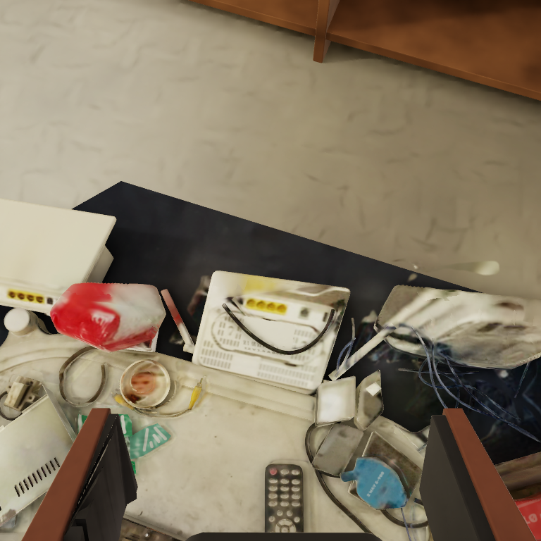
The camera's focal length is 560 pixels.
Tell me how far it is between the black remote control seen at (x=287, y=496) and the white router seen at (x=267, y=309). Use centimeters. 26.9 cm
How long would a straight line from the white charger seen at (x=327, y=411) to point (x=142, y=279) be (centimeters)? 38.2 cm
i need the depth for point (x=401, y=470)
Use centimeters. 79.9 cm
Along the viewing direction, how far away is the black remote control seen at (x=287, y=496) (centimeters)? 79.5 cm
